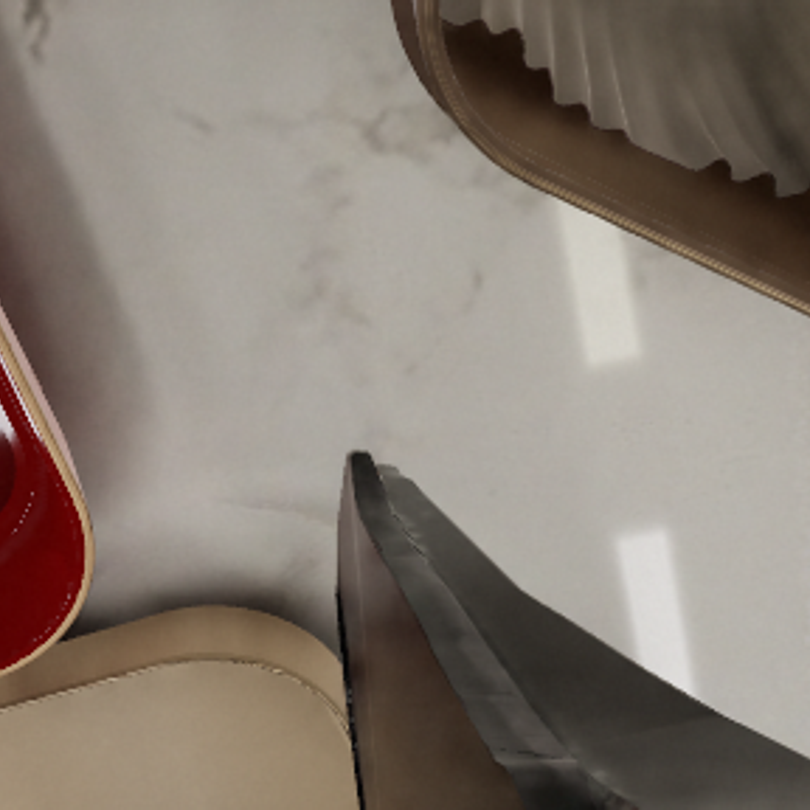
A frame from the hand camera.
The point at (752, 150) right of the gripper? Yes or no? Answer: Yes
How far in the gripper's pointing direction does the point at (752, 150) lie beyond the fingertips? Answer: 4.8 cm
